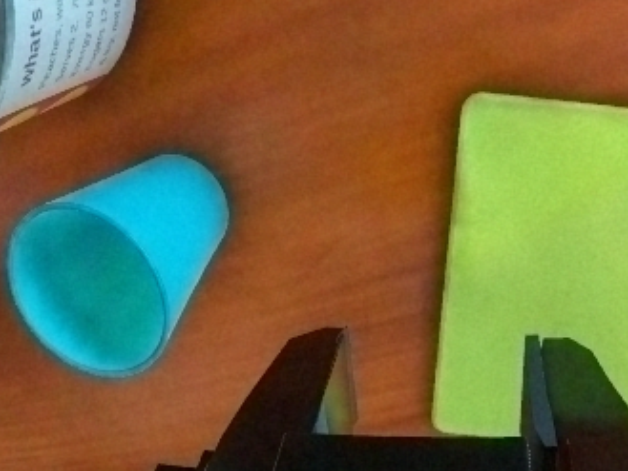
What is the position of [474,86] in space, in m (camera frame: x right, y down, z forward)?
(0.038, -0.035, 0.162)

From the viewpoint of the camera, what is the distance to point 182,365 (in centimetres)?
21.8

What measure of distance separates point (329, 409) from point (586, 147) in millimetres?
85

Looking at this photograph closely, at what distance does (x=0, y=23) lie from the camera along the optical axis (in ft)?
0.417

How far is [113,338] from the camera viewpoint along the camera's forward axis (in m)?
0.165

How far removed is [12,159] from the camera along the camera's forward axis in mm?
204

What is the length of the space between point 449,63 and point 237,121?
5.6 centimetres

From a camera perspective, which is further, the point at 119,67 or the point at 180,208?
the point at 119,67

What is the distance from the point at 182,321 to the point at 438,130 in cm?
9.6

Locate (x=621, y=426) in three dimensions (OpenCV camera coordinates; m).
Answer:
(0.050, 0.033, 0.107)

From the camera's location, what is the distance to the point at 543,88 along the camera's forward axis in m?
0.158

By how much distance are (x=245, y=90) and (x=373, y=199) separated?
4.3 cm

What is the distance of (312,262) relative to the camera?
19.2 centimetres

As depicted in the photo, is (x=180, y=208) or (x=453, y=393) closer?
(x=180, y=208)

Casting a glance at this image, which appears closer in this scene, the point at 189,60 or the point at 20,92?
the point at 20,92

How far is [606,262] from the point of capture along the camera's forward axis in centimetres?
16.6

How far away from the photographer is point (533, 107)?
6.12 inches
